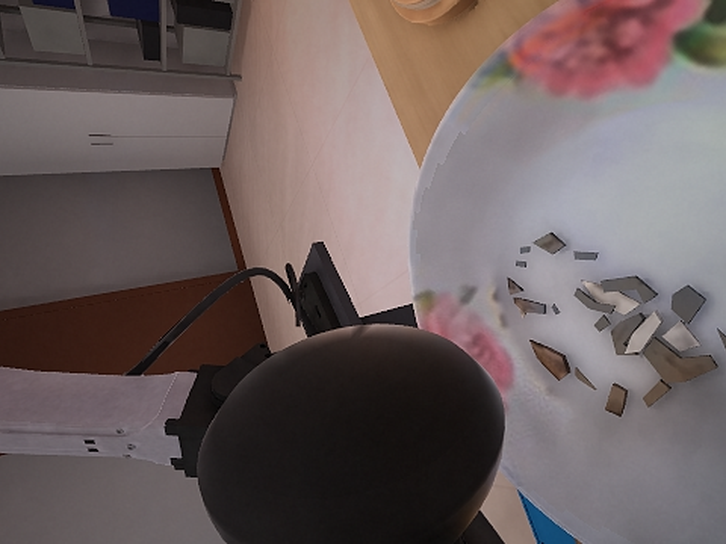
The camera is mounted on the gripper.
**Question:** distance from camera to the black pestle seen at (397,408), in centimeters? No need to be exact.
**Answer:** Approximately 6 cm

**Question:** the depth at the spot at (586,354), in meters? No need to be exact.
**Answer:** Approximately 0.18 m

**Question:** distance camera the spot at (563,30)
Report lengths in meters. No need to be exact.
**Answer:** Approximately 0.13 m

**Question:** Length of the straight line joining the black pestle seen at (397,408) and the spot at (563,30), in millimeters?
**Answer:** Approximately 143 mm

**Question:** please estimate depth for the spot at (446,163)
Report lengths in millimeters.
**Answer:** Approximately 191 mm

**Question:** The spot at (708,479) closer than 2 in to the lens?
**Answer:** No

